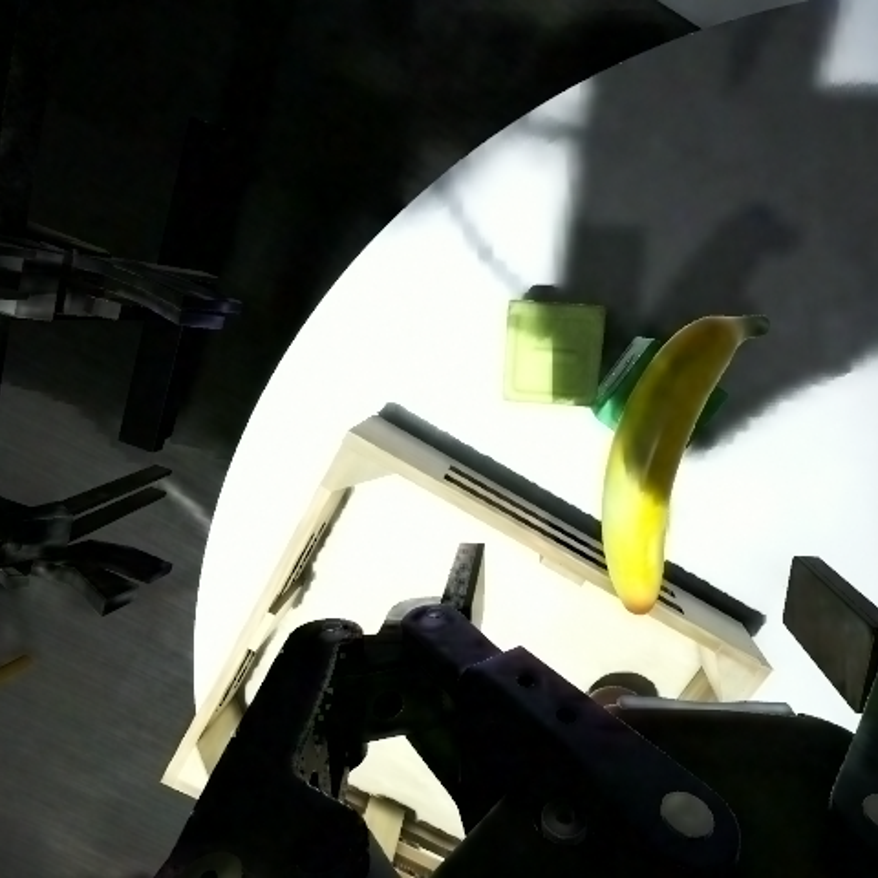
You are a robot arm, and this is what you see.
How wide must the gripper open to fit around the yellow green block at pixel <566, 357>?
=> 5.3 cm
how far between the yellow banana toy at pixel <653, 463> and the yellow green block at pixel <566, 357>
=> 7.5 cm
